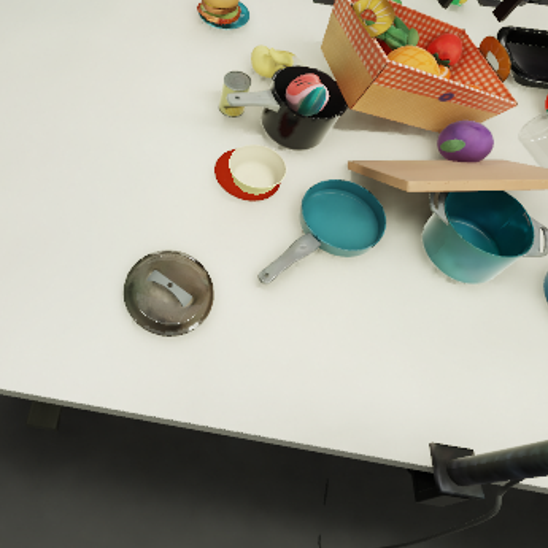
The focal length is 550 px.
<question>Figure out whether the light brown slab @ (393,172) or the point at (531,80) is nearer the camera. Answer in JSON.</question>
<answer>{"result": "light brown slab @ (393,172)"}</answer>
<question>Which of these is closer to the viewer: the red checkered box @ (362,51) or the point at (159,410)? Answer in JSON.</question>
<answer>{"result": "point at (159,410)"}</answer>
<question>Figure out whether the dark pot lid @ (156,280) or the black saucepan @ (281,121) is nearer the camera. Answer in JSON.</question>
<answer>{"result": "dark pot lid"}</answer>
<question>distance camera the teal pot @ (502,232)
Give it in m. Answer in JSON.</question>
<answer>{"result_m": 0.822}</answer>
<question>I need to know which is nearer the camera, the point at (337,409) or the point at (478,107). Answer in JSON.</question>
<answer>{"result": "point at (337,409)"}</answer>
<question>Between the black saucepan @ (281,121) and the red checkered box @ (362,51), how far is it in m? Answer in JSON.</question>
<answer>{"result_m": 0.148}</answer>
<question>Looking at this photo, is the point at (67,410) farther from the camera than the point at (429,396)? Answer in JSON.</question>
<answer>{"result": true}</answer>
